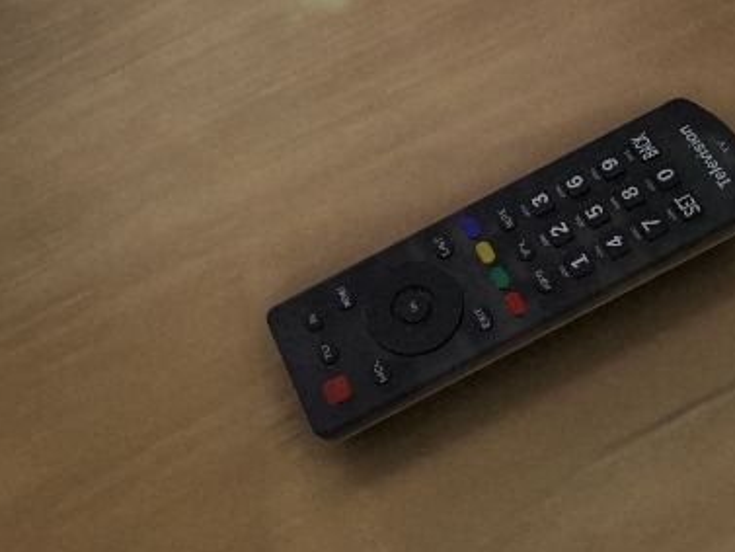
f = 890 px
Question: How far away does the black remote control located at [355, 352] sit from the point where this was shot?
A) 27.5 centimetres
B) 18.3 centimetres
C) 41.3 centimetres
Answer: A)

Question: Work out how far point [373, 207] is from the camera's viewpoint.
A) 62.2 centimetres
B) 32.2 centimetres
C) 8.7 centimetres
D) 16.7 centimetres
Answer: B)

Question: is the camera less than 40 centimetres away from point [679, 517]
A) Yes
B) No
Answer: A)

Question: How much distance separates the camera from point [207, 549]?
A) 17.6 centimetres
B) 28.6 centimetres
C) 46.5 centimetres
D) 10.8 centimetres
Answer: B)

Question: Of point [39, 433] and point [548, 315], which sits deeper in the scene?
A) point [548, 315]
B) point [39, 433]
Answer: B)

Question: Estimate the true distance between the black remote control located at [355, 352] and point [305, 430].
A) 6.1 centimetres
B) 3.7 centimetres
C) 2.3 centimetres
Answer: B)

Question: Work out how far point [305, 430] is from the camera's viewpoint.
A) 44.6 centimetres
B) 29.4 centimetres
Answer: B)

